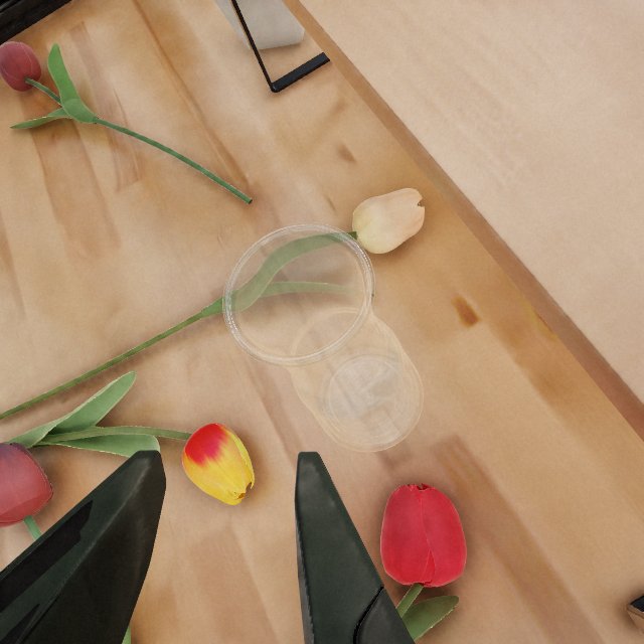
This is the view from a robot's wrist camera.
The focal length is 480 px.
tell me up or down in the wrist image to point at the tulip flower @ 409,526
Down.

how far ahead of the gripper tips is the peach tulip flower @ 370,226 along its axis
19 cm.

How much up or down, in end-effector terms, separates the jaws' aim from the yellow red tulip flower @ 225,482?
Down by 11 cm.

I want to touch the point at 549,56. How should I move, in my own frame?
Right by 8 cm; up by 8 cm; forward by 9 cm.

Is the clear vase @ 297,309 on the gripper's line, within 3 cm?
Yes.

How far is the point at 538,460 from the end effector fingertips?
19 cm.

